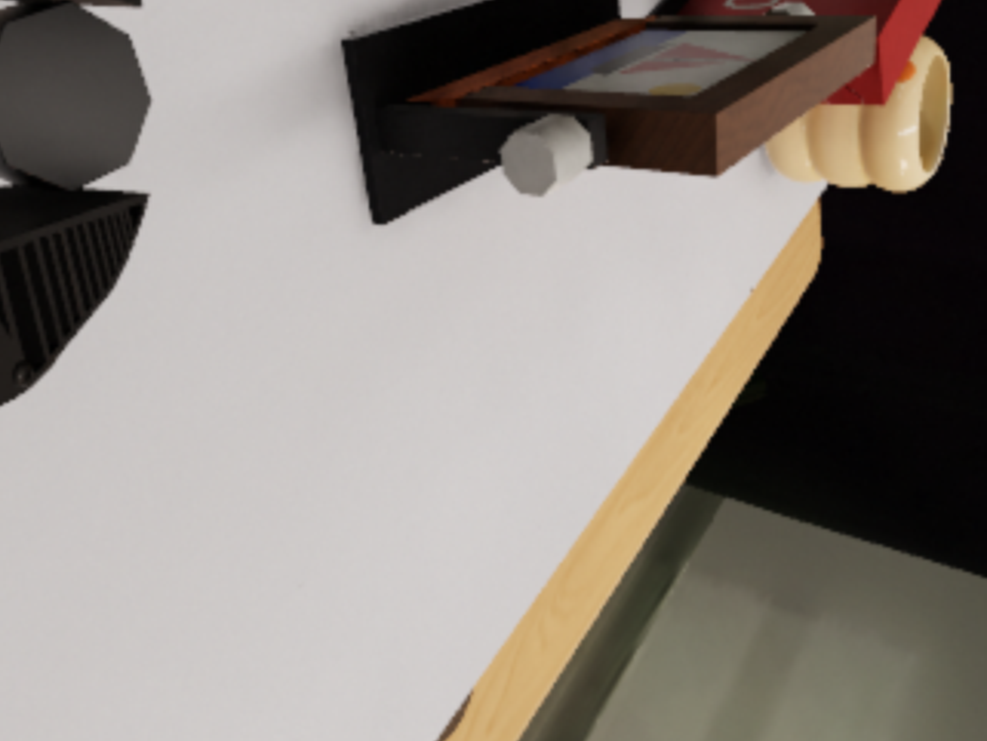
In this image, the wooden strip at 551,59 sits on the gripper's right.
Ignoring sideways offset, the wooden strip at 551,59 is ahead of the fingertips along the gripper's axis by 23.3 cm.
